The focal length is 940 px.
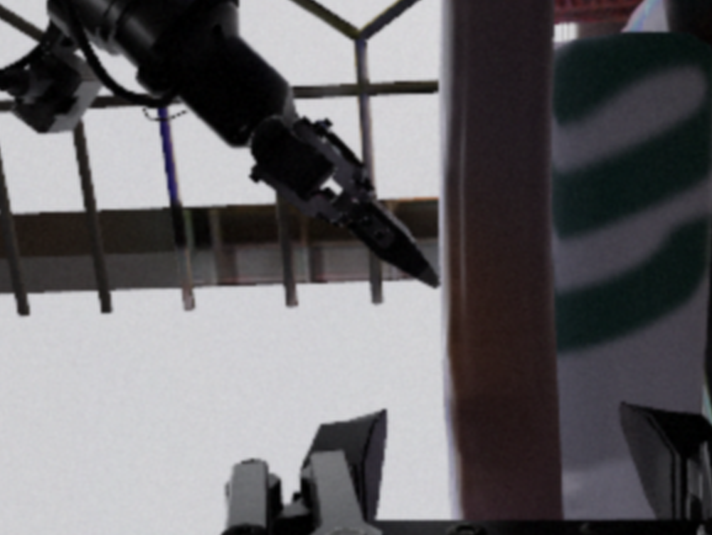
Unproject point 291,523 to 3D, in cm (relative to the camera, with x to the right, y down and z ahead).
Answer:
(-1.1, 4.5, 16.7)

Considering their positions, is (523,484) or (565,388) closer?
(523,484)

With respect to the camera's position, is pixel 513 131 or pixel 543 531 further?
pixel 513 131

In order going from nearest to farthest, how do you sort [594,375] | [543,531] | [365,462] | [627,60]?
[543,531] → [365,462] → [627,60] → [594,375]

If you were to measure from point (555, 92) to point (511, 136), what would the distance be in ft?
0.167

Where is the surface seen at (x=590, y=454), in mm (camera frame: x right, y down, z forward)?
(68, 55, 271)

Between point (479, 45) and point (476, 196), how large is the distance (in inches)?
1.29

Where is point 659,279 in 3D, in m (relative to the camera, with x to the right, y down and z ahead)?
(0.083, 0.003, 0.254)

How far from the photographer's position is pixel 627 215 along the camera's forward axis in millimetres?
250

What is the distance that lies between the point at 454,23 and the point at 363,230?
31.5 centimetres

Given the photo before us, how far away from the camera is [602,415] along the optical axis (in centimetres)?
26.7

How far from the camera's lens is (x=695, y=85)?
0.790ft

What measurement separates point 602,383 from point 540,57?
10.3 cm

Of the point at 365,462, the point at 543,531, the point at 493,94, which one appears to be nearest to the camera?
the point at 543,531

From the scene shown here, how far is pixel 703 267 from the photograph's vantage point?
25.5cm

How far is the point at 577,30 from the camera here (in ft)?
1.617

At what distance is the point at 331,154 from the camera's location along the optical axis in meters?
0.496

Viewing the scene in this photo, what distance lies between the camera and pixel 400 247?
526mm

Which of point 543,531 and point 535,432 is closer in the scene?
point 543,531

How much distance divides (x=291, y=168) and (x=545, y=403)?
0.975ft

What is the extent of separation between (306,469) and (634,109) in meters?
0.133

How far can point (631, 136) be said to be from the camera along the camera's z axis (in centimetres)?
24.4

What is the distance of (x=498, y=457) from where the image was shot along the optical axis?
21.9 centimetres
